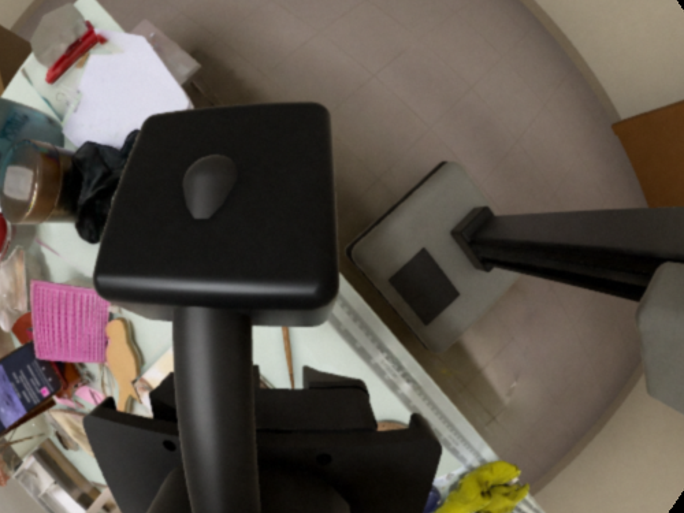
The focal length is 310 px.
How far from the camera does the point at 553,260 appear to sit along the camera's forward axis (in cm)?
51.2

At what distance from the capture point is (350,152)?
1.061 metres

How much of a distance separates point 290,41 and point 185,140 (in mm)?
1279

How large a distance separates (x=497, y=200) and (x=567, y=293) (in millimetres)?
608

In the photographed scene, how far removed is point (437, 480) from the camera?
13.12 inches

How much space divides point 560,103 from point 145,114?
166.9 cm

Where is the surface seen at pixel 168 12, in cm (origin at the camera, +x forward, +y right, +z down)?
(93.1, -76.9, -114.0)

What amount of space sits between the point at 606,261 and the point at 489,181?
84.9 cm

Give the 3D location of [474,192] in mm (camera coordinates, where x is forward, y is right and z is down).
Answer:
(906, 426, -202)

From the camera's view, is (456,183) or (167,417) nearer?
(167,417)

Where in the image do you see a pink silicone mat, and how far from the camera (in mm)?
[82, 326], 251 mm

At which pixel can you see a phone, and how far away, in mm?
[34, 378], 208 mm

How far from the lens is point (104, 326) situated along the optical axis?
27.0cm

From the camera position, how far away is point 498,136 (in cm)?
110.1

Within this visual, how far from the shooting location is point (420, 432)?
68 mm

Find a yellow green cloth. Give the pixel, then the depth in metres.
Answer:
[458,502], 0.304 metres

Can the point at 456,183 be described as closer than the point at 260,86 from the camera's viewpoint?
Yes

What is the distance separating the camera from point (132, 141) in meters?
0.239

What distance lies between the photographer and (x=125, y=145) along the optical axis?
235mm

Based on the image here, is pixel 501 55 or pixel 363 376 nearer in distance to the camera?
pixel 363 376
